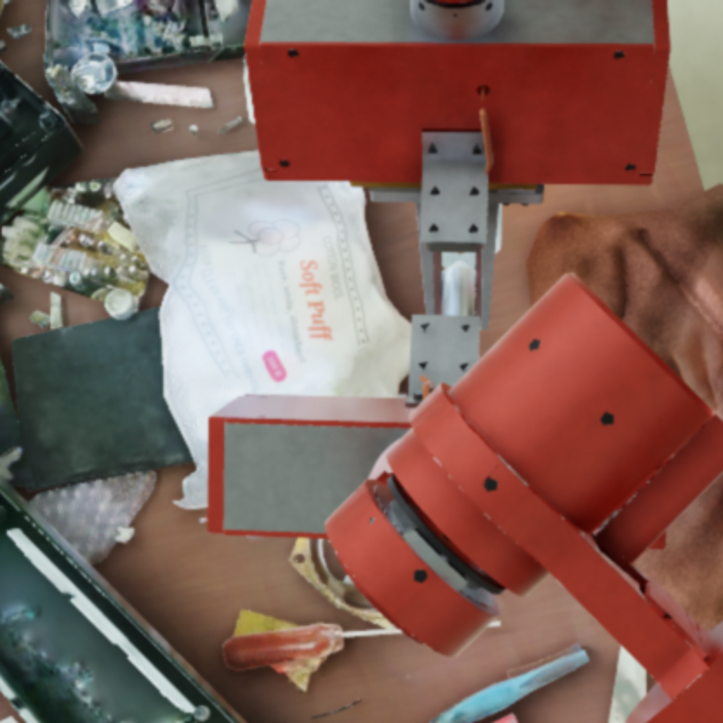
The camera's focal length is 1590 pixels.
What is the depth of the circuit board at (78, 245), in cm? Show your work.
Real size: about 7.2 cm
Opposite edges: (60, 287), (109, 177)
Size in pixels = sqrt((109 - 60)^2 + (287 - 177)^2) = 120 px
Distance = focal length * real size / size in pixels = 1590 * 7.2 / 120 = 95.4 cm
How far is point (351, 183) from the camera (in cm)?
67.2
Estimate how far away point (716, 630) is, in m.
0.429
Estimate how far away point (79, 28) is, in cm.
95.9
